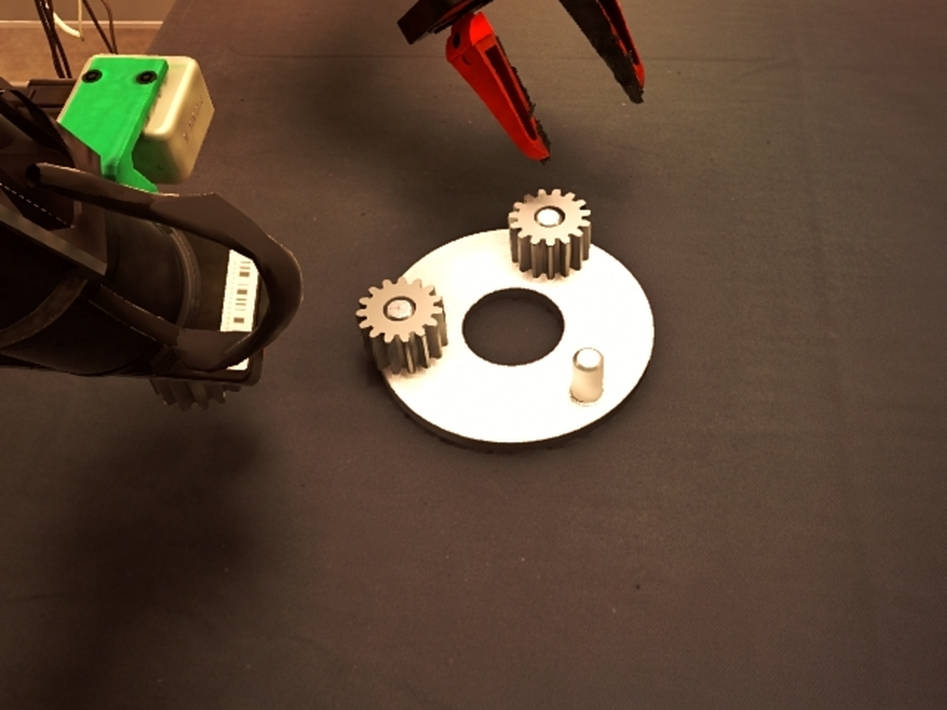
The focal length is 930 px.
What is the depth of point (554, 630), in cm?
37.1
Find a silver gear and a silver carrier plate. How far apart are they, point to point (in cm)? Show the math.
Silver gear: at (382, 333), depth ≈ 43.2 cm
Silver carrier plate: at (466, 406), depth ≈ 43.2 cm
Difference across the image ≈ 5.2 cm
Depth difference = 43.2 − 43.2 = 0.0 cm
Straight-line distance = √(difference across the image² + depth difference²) = √(5.2² + 0.0²) = 5.2 cm
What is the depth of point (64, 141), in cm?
22.5
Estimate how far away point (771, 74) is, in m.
0.583
